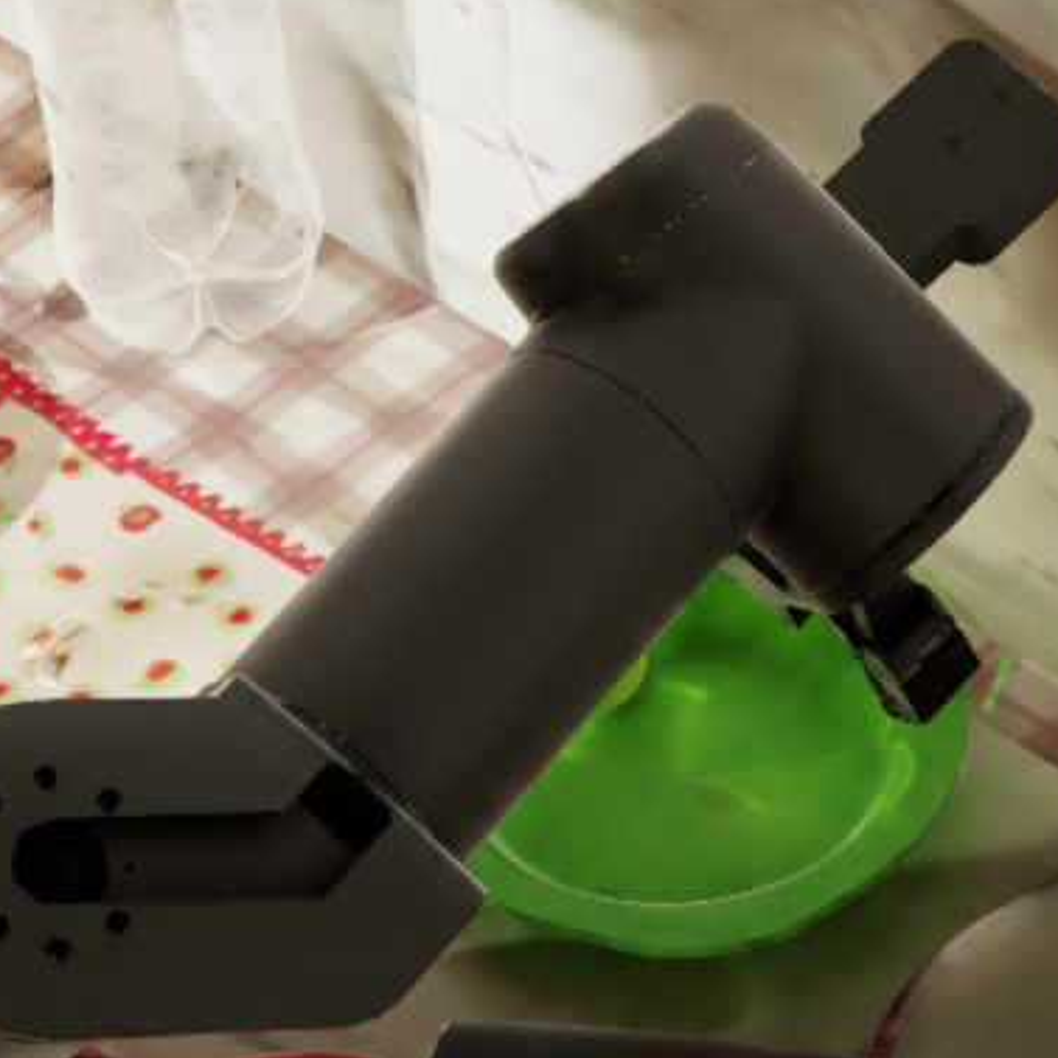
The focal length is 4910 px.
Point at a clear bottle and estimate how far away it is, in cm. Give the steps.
Pixel: (223, 242)
Edge pixels: (42, 107), (285, 71)
Span in pixels = √((285 − 42)² + (107 − 71)²) = 246 px
Physical span ≈ 9.4 cm
Depth = focal length × physical span ÷ span in pixels = 4910 × 9.4 ÷ 246 = 187.6 cm
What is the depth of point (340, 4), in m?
1.889
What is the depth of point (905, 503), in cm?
122.5
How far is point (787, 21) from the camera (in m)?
1.694
